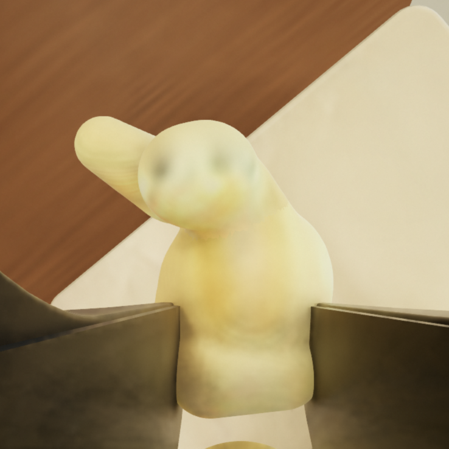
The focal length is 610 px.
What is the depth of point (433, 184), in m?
0.182
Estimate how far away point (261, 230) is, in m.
0.092
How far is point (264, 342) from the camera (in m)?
0.091
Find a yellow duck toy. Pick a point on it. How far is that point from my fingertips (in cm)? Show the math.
Where the fingertips would meet: at (237, 325), depth ≈ 10.8 cm
Yellow duck toy: at (217, 259), depth ≈ 9.2 cm
Ahead = object depth - fingertip depth = 9.2 - 10.8 = -1.6 cm
Right of the fingertips ≈ -0.3 cm
Down from the fingertips ≈ -1.3 cm
Total distance = sqrt(ahead^2 + right^2 + down^2) = sqrt((-1.6)^2 + (-0.3)^2 + (-1.3)^2) = 2.1 cm
